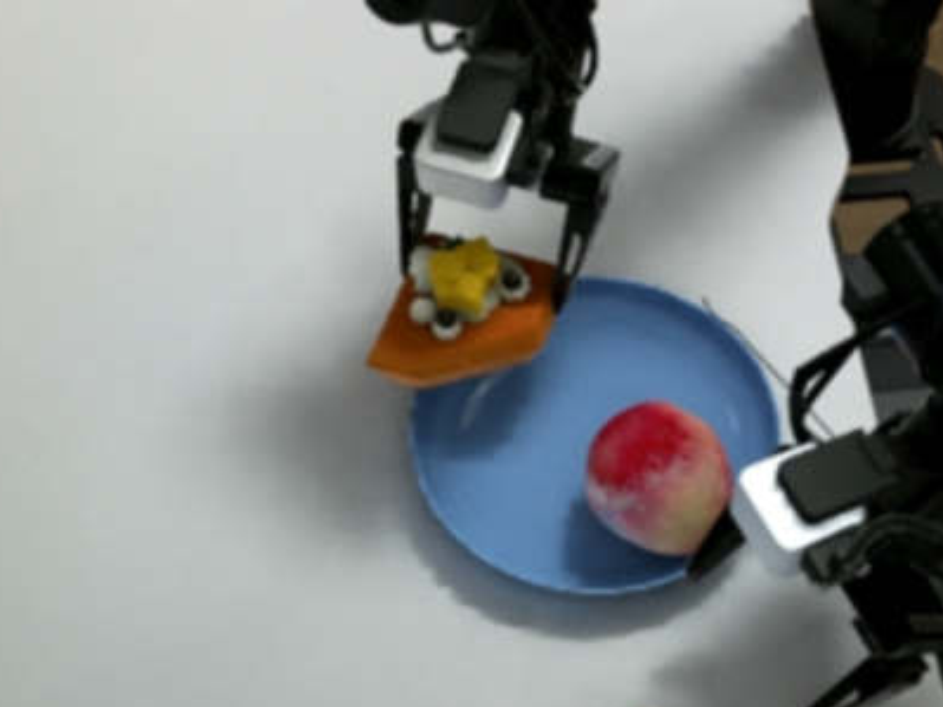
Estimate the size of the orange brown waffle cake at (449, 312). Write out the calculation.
Actual size: about 7.8 cm
Edges: (398, 290), (535, 349)
Size in the image = sqrt((535 - 398)^2 + (349 - 290)^2) = 149 px
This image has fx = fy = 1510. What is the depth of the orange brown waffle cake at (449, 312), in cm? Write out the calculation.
Depth = focal length * actual size / size in the image = 1510 * 7.8 / 149 = 79.0 cm
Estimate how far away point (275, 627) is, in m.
0.77
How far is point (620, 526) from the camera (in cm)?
75.8
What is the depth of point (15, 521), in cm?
79.1
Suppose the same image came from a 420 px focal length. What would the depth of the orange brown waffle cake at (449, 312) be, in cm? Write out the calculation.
Depth = focal length * actual size / size in the image = 420 * 7.8 / 149 = 22.0 cm
